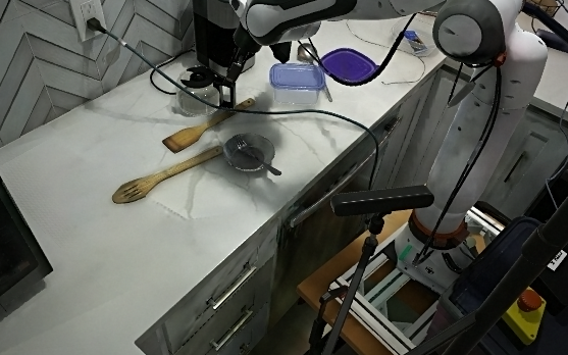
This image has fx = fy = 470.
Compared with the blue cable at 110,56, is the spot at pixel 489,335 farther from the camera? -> no
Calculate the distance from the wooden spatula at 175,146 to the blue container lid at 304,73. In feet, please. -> Estimated: 1.4 feet.
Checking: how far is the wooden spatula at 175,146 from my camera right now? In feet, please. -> Looks like 4.0 feet.
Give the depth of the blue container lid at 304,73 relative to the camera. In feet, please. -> About 4.5 feet from the camera.
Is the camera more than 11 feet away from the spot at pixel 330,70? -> no
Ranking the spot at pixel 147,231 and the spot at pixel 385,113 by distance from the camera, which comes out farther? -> It's the spot at pixel 385,113.
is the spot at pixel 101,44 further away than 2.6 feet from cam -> yes
